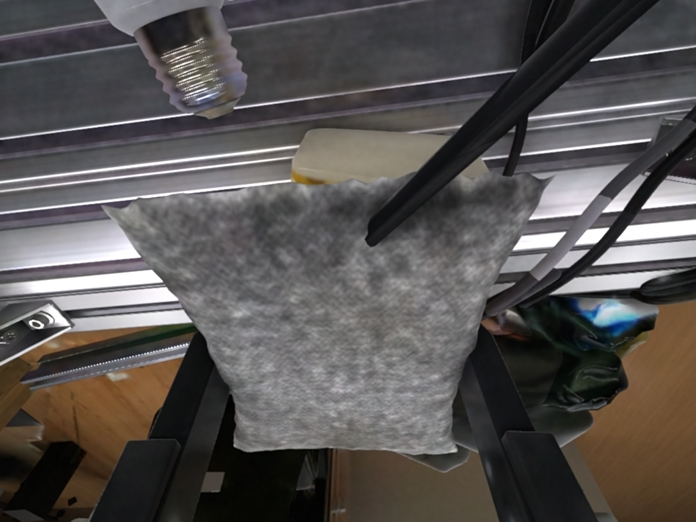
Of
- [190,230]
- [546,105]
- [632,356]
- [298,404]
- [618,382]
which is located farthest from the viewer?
[632,356]

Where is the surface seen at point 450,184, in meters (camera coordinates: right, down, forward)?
(0.021, -0.016, 0.066)

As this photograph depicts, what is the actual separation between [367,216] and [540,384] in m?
0.720

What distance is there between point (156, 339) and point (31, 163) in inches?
9.59

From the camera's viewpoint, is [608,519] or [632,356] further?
[632,356]

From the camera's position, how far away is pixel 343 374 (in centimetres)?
9.2

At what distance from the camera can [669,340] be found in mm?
1342

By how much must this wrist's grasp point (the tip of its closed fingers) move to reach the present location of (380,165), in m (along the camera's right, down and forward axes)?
(0.015, -0.064, 0.025)

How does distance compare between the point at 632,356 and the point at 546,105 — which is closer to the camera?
the point at 546,105

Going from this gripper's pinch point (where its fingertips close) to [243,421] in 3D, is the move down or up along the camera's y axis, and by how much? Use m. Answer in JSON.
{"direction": "down", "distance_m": 0.029}

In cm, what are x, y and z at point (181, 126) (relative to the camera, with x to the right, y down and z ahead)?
(-8.9, -7.2, 17.1)

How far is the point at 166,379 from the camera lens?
1558mm

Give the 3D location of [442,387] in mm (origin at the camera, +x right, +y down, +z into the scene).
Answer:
(28, 38, 97)

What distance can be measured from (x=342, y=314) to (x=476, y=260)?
0.108 feet

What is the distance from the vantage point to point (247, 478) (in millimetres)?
832

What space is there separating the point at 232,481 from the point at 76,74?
0.956 meters

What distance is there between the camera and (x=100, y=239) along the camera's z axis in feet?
0.665

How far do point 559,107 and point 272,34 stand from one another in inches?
5.39

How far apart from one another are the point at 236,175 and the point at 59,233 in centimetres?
12.5

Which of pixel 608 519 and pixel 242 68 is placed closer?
pixel 608 519

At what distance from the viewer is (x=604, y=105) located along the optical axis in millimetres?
154

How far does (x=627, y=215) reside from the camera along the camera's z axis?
0.522 feet

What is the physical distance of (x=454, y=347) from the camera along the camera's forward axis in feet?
0.285

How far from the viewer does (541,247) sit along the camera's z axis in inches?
7.93

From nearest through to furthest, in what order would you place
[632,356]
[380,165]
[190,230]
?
1. [190,230]
2. [380,165]
3. [632,356]

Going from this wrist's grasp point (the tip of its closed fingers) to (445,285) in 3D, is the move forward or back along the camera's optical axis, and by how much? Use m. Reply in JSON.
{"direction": "back", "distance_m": 0.032}

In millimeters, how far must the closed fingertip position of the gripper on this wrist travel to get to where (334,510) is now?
1599
